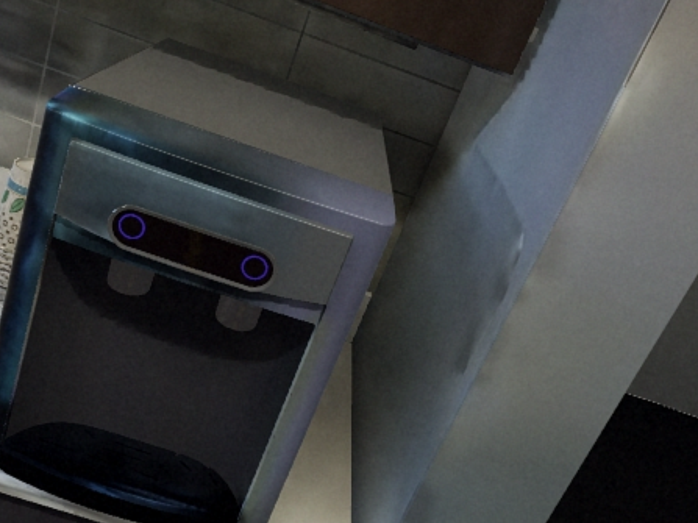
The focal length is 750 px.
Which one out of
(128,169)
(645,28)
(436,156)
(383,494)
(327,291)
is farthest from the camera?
(436,156)

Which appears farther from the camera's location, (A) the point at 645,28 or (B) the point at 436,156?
(B) the point at 436,156

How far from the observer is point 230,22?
4.117 ft

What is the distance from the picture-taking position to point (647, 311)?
0.731 meters

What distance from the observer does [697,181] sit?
2.234 ft

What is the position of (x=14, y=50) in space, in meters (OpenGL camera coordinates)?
(-0.581, 0.366, -1.272)

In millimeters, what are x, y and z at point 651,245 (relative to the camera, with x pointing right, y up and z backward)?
(281, 14, -705)

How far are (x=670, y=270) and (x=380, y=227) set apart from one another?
0.277 metres

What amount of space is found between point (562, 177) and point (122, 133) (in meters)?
0.424

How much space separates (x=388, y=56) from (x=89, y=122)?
683 millimetres

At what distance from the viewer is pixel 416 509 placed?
2.708ft

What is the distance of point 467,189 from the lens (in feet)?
3.396

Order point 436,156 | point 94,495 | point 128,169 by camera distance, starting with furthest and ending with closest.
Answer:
1. point 436,156
2. point 94,495
3. point 128,169

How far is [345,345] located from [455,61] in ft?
1.856

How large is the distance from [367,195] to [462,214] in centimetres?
25.4

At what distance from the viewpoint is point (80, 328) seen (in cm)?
86.8

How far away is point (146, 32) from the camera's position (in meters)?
1.261

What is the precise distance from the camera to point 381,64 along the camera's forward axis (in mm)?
1283

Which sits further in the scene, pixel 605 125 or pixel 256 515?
pixel 256 515

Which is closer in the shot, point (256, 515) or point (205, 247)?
point (205, 247)

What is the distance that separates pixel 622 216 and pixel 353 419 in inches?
26.66

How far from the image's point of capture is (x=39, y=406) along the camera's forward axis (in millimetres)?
890

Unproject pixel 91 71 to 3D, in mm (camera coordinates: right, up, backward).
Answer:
(-451, 333, -1286)
